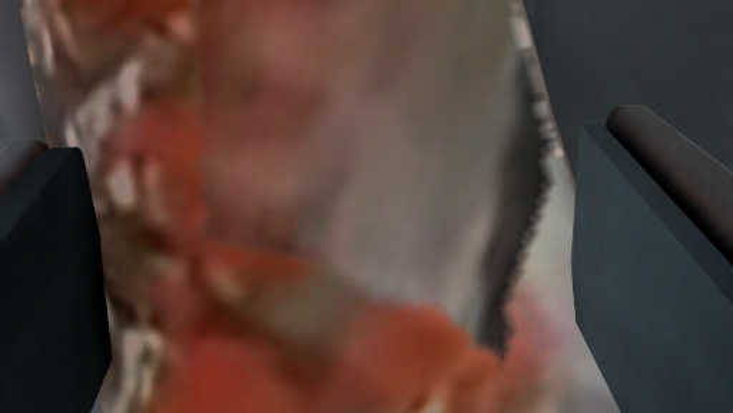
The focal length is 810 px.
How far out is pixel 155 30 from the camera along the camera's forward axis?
0.260ft

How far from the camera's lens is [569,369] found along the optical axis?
3.19 inches

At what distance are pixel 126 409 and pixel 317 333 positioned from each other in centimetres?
2.1

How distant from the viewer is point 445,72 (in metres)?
0.08

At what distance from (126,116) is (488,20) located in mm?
39

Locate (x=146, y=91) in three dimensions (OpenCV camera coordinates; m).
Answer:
(-0.022, -0.011, 0.079)

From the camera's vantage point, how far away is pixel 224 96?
0.261 feet

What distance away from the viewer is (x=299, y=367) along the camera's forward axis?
7.6 centimetres

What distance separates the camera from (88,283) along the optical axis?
0.07 m

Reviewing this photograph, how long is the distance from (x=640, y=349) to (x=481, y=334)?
0.02m

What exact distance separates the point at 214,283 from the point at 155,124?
1.7 centimetres

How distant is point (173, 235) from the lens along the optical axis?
78 millimetres

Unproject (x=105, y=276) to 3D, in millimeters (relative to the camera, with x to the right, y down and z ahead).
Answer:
(-26, 7, 79)

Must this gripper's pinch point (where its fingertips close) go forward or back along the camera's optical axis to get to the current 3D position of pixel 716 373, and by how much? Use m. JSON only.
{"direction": "back", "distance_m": 0.030}

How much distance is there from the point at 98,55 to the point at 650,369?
5.8cm

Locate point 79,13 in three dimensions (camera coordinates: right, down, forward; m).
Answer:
(-0.029, -0.019, 0.080)

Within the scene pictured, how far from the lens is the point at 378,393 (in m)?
0.08

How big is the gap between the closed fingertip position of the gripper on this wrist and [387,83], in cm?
1.6

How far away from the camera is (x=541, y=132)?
0.08m

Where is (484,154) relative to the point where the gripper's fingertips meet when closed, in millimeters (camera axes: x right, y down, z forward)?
(15, -8, 3)

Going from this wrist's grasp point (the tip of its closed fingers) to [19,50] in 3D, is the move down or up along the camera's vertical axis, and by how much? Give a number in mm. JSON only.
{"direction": "up", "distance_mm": 40}
